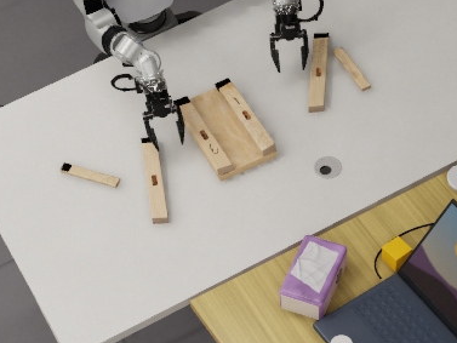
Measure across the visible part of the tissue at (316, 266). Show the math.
Physical size ≈ 6.8 cm
Edges: (298, 258), (329, 273)
Size in pixels = √((329 - 298)² + (273 - 258)²) = 34 px
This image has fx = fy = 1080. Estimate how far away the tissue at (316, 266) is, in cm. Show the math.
Distance = focal length × physical size / size in pixels = 1080 × 6.8 / 34 = 216.0 cm
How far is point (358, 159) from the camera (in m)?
2.329
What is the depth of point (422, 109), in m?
2.385
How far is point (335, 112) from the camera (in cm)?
241.2
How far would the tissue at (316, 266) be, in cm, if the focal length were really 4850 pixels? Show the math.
Distance = focal length × physical size / size in pixels = 4850 × 6.8 / 34 = 970.0 cm
